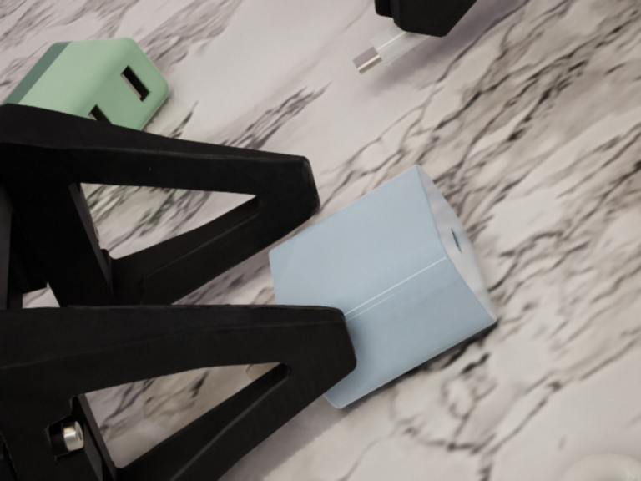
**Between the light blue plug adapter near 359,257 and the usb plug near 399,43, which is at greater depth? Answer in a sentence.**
Comparing the light blue plug adapter near 359,257 with the usb plug near 399,43, the object at greater depth is the usb plug.

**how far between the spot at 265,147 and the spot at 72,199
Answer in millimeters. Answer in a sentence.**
The distance separating the spot at 265,147 and the spot at 72,199 is roughly 94 millimetres.

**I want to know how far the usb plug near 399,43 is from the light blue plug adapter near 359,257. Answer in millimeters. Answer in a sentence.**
Measured point to point, the usb plug near 399,43 and the light blue plug adapter near 359,257 are 102 millimetres apart.

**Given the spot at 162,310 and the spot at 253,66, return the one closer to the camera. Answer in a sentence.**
In the depth comparison of the spot at 162,310 and the spot at 253,66, the closer one is the spot at 162,310.

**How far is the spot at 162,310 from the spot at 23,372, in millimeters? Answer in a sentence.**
The distance separating the spot at 162,310 and the spot at 23,372 is roughly 34 millimetres.

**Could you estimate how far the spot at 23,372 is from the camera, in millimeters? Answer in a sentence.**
Looking through the camera, the spot at 23,372 is about 312 millimetres away.

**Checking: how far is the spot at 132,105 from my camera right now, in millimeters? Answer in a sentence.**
The distance from the camera to the spot at 132,105 is 518 millimetres.

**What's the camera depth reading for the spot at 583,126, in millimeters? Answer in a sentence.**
The image puts the spot at 583,126 at a depth of 391 millimetres.

